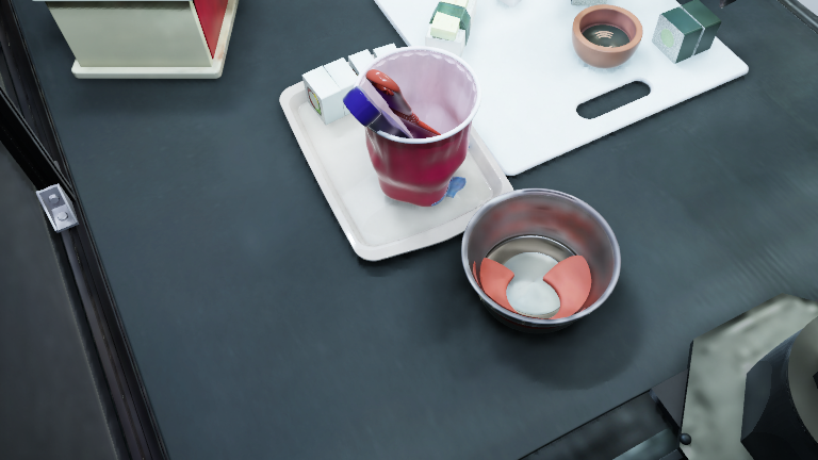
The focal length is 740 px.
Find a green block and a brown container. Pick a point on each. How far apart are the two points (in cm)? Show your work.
Green block: at (680, 33), depth ≈ 69.9 cm
Brown container: at (601, 33), depth ≈ 73.6 cm
Gap in the image plane ≈ 6.6 cm
Depth gap = 73.6 - 69.9 = 3.7 cm
Straight-line distance = √(gap in the image plane² + depth gap²) = √(6.6² + 3.7²) = 7.6 cm
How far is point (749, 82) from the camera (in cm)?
72.0
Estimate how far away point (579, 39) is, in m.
0.71
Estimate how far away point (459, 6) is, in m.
0.73
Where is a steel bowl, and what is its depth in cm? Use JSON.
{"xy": [511, 231], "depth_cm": 61.7}
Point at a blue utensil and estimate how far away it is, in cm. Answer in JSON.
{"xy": [376, 122], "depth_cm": 53.8}
